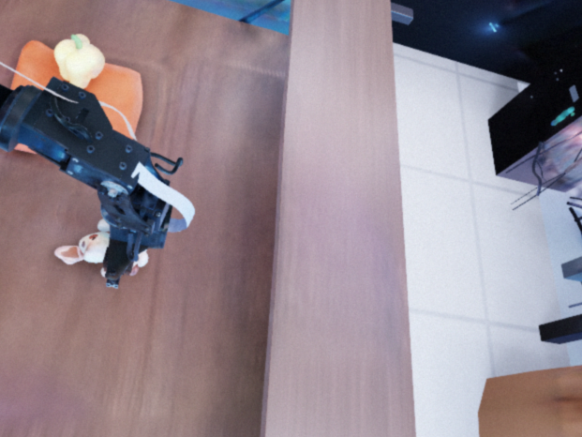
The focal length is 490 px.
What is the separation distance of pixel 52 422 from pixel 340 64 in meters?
0.489

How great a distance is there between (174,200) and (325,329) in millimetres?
182

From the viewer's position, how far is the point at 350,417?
422 millimetres

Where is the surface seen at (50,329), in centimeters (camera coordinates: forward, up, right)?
(48.9, -11.2, -24.3)

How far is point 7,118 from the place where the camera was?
0.306 meters

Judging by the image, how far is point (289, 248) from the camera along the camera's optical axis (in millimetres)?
466

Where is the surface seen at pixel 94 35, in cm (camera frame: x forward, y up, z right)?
(64.2, 24.5, -26.3)

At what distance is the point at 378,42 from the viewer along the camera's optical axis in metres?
0.620

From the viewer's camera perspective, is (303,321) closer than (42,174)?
Yes

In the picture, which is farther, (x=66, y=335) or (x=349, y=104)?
(x=349, y=104)

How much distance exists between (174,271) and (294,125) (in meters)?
0.212

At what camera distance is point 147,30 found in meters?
0.673

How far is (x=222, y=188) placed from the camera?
0.613 meters

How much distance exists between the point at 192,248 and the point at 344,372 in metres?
0.234

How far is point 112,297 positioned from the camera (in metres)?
0.520

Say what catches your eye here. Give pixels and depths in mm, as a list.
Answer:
- yellow bell pepper toy (70, 59): 540 mm

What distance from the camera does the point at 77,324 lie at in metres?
0.499
